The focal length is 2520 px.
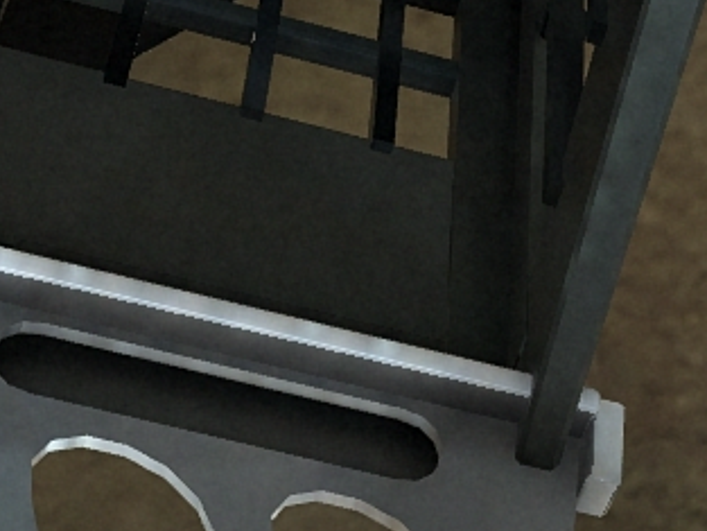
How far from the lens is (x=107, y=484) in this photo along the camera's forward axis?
1.322m

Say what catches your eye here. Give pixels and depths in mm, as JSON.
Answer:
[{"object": "grey dishwasher cutlery basket", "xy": [251, 328], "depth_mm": 171}]

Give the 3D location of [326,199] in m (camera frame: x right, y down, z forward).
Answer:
(-0.002, -0.005, 0.198)

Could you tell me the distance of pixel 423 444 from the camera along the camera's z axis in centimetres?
17.6

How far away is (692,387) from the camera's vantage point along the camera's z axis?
1.264 metres

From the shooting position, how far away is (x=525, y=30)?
0.223m

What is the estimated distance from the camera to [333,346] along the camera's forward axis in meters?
0.172

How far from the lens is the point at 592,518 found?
4.320 ft

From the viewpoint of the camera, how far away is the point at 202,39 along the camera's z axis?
1.167 m

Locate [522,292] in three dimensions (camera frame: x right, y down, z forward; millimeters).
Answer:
(12, 2, 185)

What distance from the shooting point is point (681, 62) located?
16.7cm
